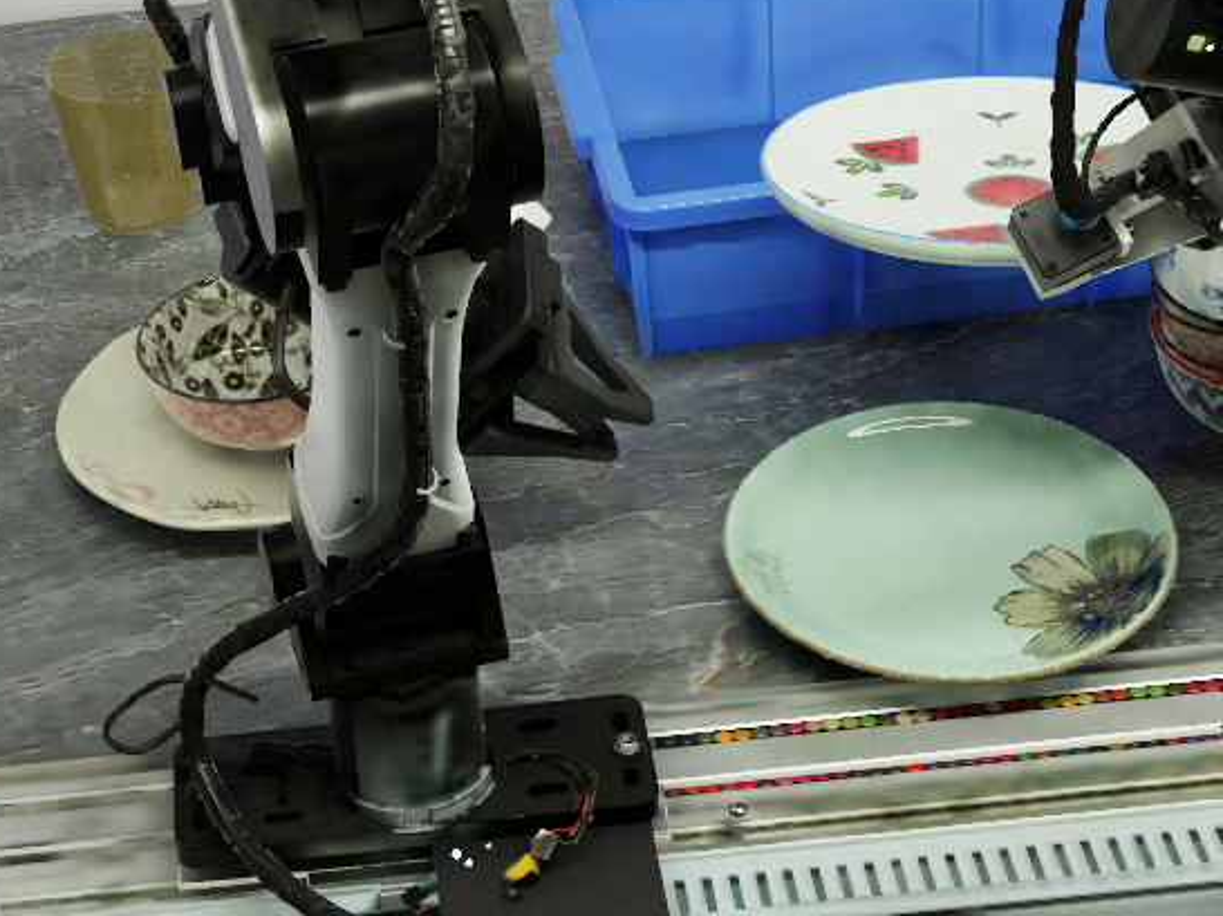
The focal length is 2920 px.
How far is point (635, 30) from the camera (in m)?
1.62
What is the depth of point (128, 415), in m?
1.47
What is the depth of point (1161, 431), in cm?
140.0
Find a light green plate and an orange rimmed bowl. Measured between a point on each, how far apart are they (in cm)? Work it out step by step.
Light green plate: at (825, 525), depth ≈ 134.7 cm
Orange rimmed bowl: at (1188, 393), depth ≈ 135.1 cm
Difference in the image plane ≈ 17.9 cm
Depth difference = 135.1 - 134.7 = 0.4 cm
Distance = √(difference in the image plane² + depth difference²) = √(17.9² + 0.4²) = 17.9 cm
